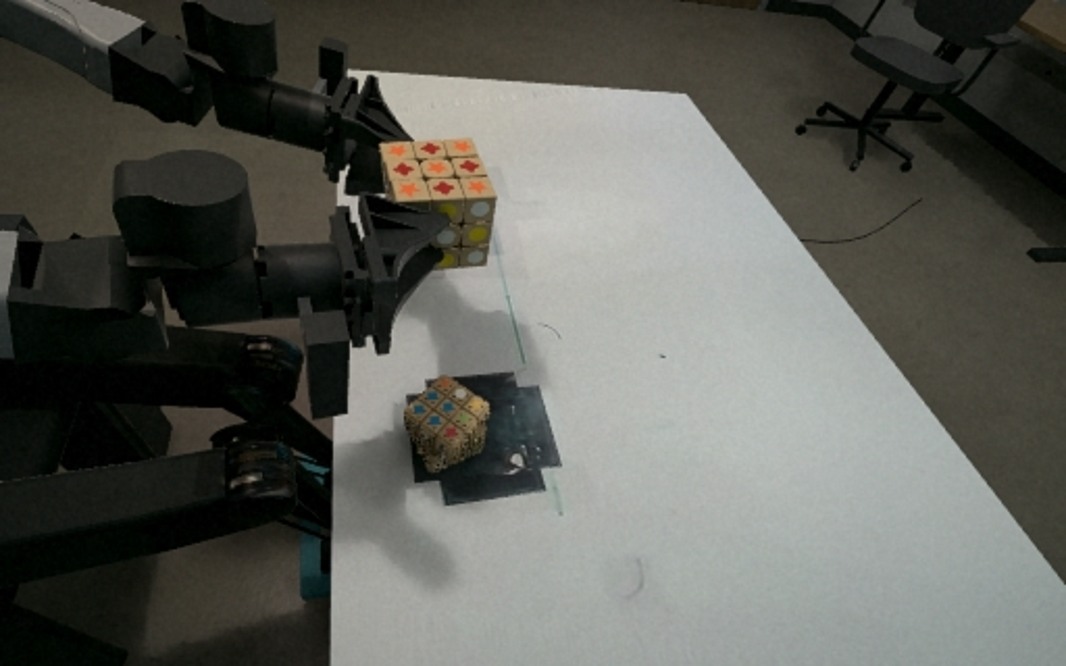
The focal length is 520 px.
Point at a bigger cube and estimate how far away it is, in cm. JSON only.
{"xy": [432, 188], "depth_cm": 46.1}
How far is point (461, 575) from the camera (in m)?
0.48
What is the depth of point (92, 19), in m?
0.47
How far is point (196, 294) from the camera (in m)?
0.35
